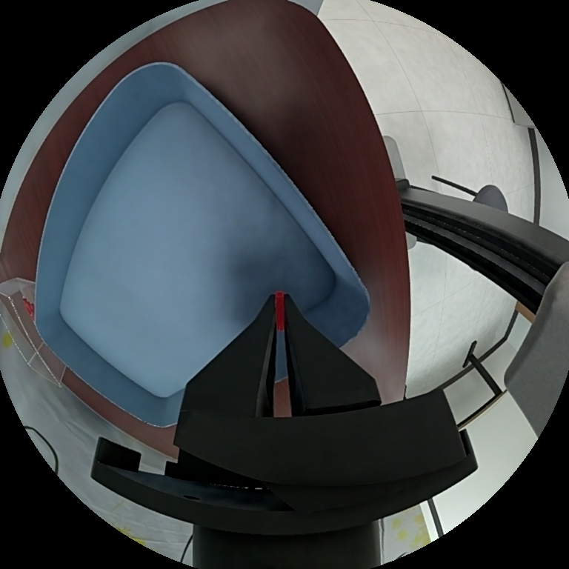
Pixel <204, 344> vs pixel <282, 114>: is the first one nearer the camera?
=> no
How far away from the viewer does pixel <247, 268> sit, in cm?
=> 12.7
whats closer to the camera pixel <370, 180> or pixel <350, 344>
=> pixel <370, 180>
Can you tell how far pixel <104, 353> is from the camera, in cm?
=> 15.7
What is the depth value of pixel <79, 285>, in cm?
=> 11.8
